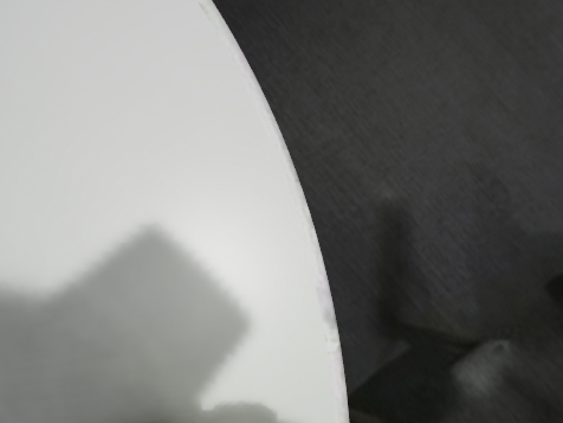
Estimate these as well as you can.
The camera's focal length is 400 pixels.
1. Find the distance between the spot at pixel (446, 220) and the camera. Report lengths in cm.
149.4 cm
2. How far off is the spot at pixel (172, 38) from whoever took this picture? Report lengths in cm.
19.9 cm
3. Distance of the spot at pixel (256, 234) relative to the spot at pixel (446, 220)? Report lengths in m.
1.379 m
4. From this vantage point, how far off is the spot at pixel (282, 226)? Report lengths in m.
0.213 m
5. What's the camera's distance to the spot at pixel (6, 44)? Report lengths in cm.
17.1 cm
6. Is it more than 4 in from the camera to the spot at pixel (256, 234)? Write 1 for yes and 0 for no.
1
